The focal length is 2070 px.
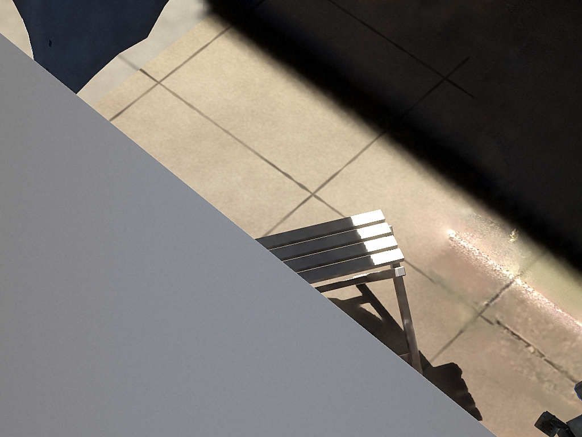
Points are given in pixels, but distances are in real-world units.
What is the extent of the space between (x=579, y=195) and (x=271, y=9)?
3.038 feet

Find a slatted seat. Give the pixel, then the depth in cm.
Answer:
(343, 225), 445.3 cm

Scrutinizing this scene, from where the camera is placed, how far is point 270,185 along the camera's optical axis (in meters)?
4.885

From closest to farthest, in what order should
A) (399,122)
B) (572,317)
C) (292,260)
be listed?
(292,260) < (572,317) < (399,122)

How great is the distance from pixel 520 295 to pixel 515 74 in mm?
670

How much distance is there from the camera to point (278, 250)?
439.9 centimetres

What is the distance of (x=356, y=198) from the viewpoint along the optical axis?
4874 millimetres

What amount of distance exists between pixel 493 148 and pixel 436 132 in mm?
144

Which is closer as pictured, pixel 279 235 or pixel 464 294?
pixel 279 235

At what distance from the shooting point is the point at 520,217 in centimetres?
486.5

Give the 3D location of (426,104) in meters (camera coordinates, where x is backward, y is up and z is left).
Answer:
(-5.061, 0.277, -0.332)

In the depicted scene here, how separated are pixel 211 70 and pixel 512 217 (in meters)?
0.835

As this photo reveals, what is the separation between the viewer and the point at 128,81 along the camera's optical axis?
505.7 cm

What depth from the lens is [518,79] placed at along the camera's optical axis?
5.123m

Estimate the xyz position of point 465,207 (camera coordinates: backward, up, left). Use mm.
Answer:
(-4875, 25, -410)

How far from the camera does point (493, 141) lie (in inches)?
196.88

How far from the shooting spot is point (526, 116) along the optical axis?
5.052 m

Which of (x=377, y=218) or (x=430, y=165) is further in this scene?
(x=430, y=165)
